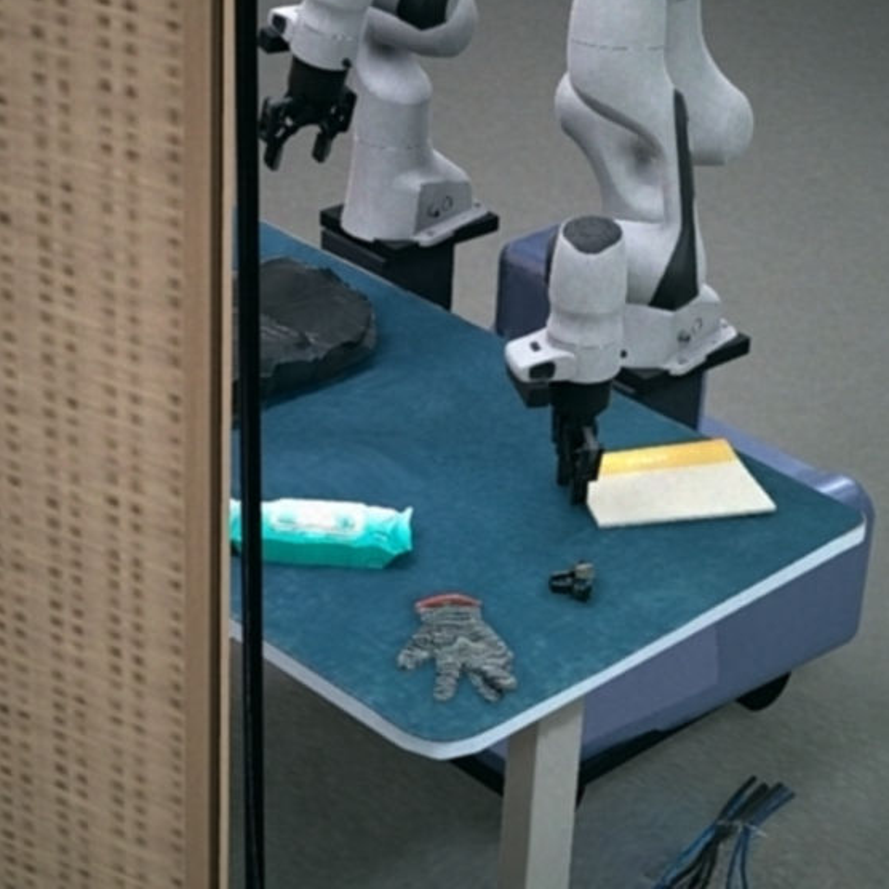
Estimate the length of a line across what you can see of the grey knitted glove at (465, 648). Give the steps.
Real size ≈ 11.2 cm
Endpoints: (403, 650), (506, 647)
Size in pixels = √((506 − 403)² + (650 − 647)²) = 103 px
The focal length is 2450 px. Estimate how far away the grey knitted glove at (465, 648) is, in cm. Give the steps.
Distance = focal length × real size / size in pixels = 2450 × 11.2 / 103 = 266.4 cm
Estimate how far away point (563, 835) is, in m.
2.98
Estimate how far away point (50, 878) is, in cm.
223.1
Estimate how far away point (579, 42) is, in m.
2.79
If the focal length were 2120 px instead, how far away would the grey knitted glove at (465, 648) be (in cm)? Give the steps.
Distance = focal length × real size / size in pixels = 2120 × 11.2 / 103 = 230.5 cm
